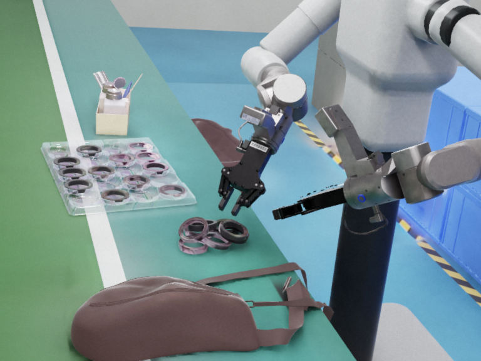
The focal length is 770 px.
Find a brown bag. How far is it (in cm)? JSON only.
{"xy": [148, 327], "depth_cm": 109.9}
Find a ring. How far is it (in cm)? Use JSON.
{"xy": [244, 235], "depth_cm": 143.7}
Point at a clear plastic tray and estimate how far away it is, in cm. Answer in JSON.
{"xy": [76, 201], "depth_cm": 154.6}
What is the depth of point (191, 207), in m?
1.590
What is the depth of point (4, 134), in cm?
184.2
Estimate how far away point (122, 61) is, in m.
2.567
